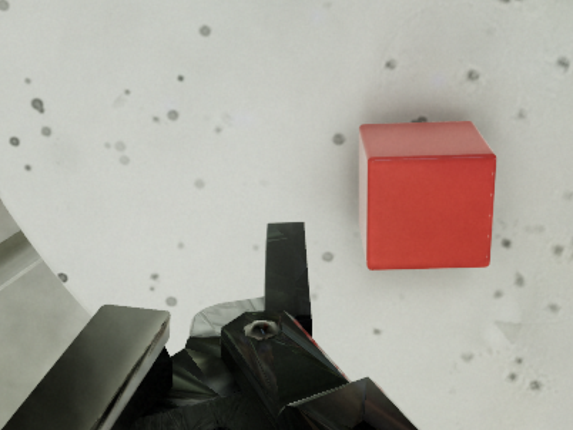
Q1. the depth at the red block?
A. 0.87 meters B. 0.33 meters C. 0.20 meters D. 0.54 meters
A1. C

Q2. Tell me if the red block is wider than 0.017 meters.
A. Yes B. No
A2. A

